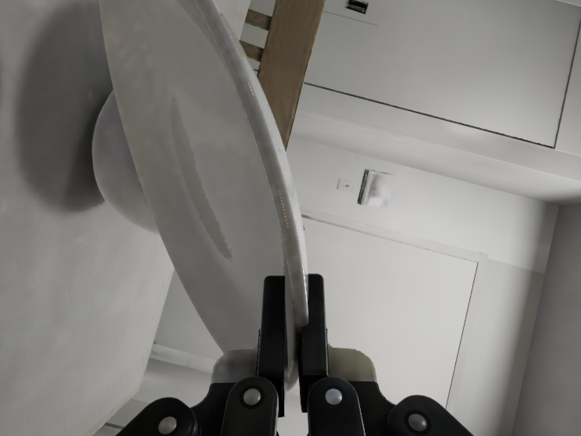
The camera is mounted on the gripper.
How far does pixel (203, 417) lie from the point of view of this shot? Use centimeters. A rough figure will do. Number only.
10
How far is pixel (217, 162) to pixel (258, 351)? Use centimeters. A rough figure will do. Number only.
10
Check if pixel (348, 402) is closer to camera than pixel (2, 349). True or false?
True
Estimate how far pixel (310, 380) lies from pixel (2, 349) in the physical scene. Use centimeters. A rough figure will do. Number only.
27
